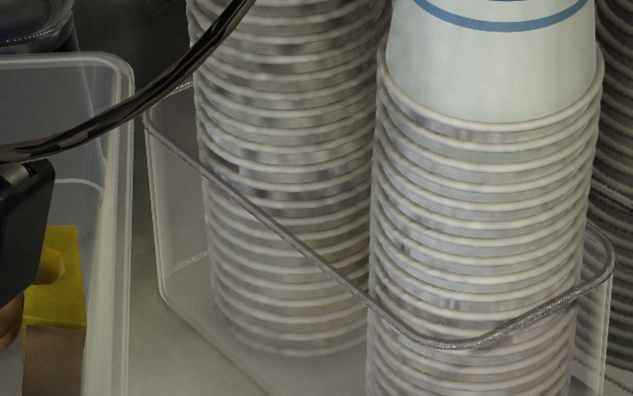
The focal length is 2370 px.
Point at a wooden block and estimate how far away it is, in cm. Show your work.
Position in the image: (50, 355)
Edge pixels: (23, 360), (82, 363)
Size in pixels = √((82 − 23)² + (363 − 360)²) = 59 px
True size ≈ 2.6 cm
Depth = focal length × true size / size in pixels = 2370 × 2.6 / 59 = 104.4 cm
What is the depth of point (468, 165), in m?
0.897
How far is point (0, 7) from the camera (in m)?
1.130
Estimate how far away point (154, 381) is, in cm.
107.4
